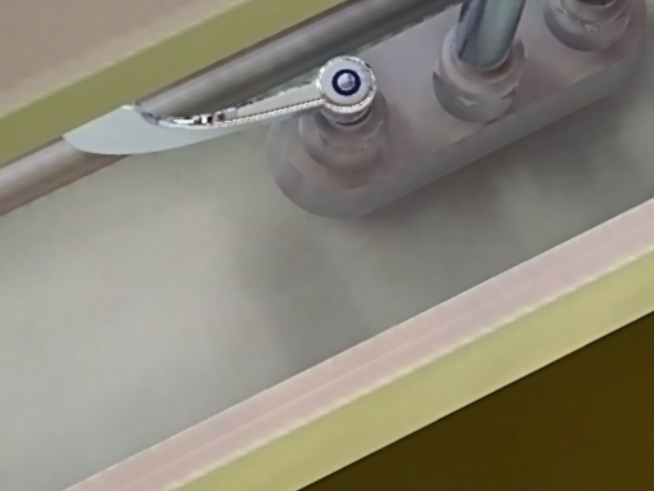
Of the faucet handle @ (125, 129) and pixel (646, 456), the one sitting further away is pixel (646, 456).
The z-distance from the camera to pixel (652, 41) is 40.9 inches.
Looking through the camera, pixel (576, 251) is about 35.5 inches away.
